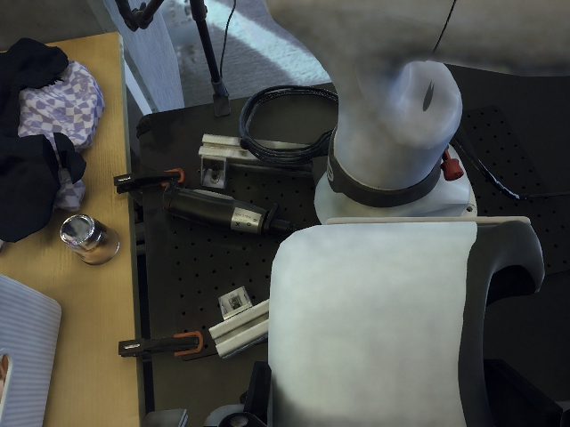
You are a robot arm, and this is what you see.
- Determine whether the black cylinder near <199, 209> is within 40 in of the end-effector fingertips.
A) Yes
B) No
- A) Yes
